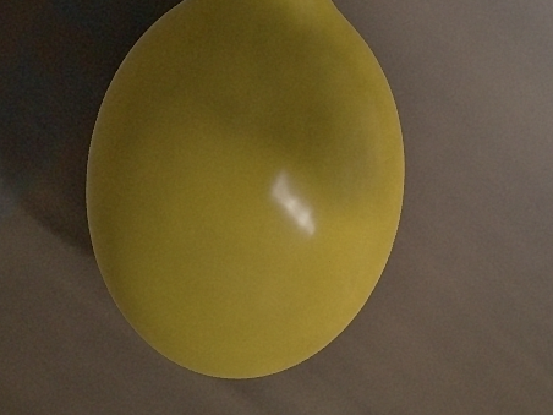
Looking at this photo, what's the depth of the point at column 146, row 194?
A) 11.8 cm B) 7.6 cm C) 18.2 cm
C) 18.2 cm
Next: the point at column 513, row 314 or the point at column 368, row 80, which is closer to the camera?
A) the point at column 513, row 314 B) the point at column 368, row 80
B) the point at column 368, row 80
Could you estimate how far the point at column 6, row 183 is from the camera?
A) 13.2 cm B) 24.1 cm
B) 24.1 cm
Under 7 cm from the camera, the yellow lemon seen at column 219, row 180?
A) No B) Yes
A) No
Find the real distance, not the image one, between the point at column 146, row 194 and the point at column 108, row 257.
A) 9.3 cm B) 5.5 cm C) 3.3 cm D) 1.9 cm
D) 1.9 cm
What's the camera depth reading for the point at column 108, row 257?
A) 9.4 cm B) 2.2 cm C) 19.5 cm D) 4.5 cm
C) 19.5 cm
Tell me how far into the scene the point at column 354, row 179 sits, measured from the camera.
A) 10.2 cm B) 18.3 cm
B) 18.3 cm
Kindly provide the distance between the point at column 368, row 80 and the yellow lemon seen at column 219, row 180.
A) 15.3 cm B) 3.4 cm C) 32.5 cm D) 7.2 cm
B) 3.4 cm
